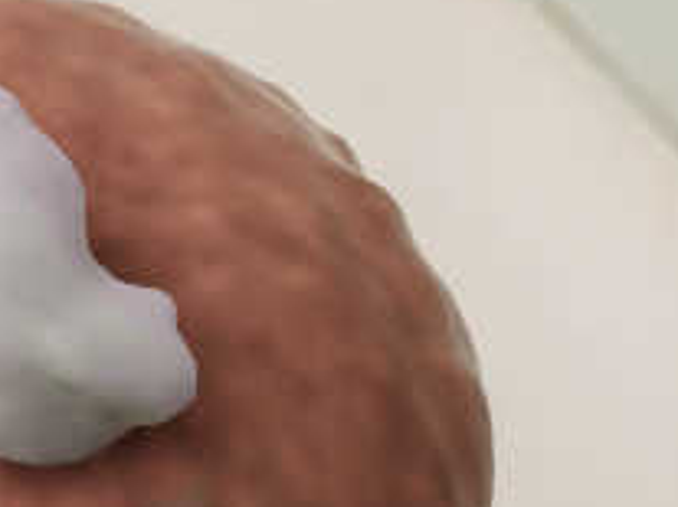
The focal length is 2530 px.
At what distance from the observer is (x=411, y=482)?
0.413ft

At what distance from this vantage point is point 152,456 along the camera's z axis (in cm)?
11.8

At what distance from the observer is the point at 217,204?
0.12 meters

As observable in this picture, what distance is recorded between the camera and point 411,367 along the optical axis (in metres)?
0.13

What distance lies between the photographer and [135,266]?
0.399 feet

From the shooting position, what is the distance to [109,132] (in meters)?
0.13
